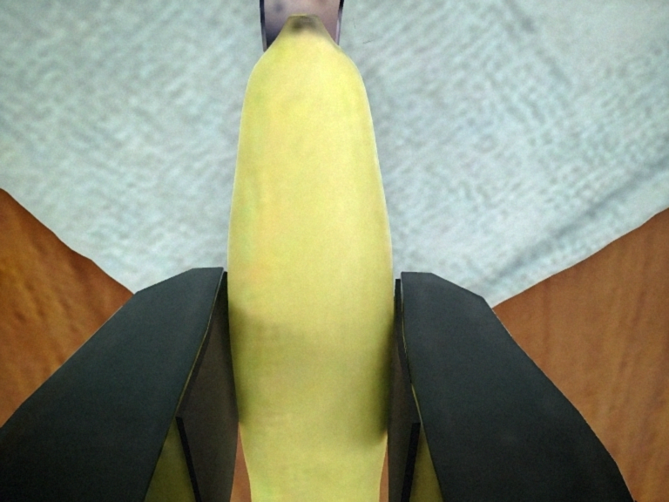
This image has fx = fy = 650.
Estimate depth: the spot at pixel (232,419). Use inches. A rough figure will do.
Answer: 3 inches
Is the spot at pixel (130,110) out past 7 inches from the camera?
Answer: No
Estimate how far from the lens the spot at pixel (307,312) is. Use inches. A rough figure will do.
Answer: 3 inches
